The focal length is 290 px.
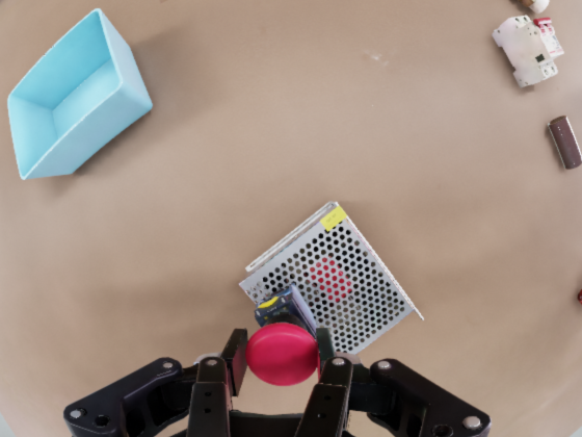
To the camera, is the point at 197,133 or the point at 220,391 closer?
the point at 220,391

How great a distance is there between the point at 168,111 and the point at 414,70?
24.3 centimetres

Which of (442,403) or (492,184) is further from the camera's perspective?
(492,184)

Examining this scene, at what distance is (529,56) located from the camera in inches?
7.67

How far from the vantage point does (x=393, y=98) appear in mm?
240

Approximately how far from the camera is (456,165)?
24.3 centimetres

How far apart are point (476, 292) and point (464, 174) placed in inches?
4.96

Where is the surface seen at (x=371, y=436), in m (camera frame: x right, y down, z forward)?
(0.096, 0.265, 0.268)

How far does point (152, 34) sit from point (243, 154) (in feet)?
0.58

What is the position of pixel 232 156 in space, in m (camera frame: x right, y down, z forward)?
(-0.052, -0.055, 0.247)

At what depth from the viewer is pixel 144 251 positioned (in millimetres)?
255

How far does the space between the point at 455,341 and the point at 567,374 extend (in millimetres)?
304

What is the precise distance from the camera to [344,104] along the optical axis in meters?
0.24

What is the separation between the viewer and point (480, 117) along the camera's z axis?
0.24 m

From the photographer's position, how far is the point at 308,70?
0.786 feet

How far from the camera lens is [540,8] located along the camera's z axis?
199 mm

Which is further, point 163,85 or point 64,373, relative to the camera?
point 64,373
